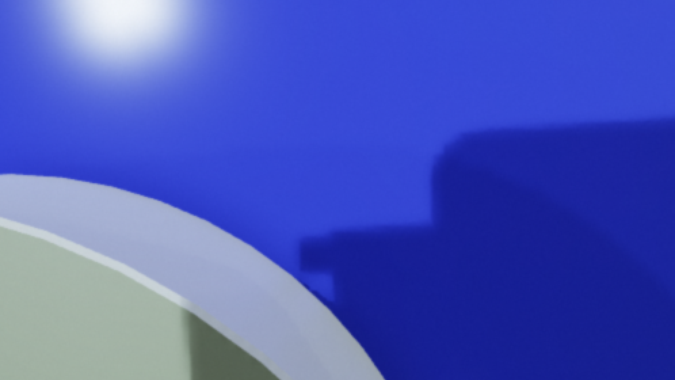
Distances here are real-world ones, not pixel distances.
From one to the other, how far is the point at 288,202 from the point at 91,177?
0.023m

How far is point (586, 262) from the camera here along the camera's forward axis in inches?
4.67

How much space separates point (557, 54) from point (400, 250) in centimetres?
2.9

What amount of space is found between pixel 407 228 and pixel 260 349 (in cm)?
4.9

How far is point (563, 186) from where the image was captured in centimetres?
11.8

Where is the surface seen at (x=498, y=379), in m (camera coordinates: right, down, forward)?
(0.019, 0.022, 0.119)

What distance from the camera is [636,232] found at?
0.119 meters

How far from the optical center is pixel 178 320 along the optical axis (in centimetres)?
7.0

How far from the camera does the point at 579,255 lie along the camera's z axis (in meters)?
0.119

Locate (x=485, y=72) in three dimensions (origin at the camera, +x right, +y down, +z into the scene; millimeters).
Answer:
(17, -14, 118)

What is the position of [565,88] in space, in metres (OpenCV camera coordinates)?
(0.027, -0.012, 0.118)

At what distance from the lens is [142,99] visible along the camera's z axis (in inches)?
4.64

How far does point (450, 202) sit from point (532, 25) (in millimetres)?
23

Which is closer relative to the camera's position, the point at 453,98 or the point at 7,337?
the point at 7,337

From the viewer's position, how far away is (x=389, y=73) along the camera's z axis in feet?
0.386

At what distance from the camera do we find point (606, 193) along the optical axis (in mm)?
118

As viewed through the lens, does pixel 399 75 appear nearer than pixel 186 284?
No

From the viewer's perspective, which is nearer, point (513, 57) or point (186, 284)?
point (186, 284)

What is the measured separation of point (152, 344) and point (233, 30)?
5.5 centimetres

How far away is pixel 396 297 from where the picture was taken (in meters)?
0.119

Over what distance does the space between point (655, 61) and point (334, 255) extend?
1.71 inches
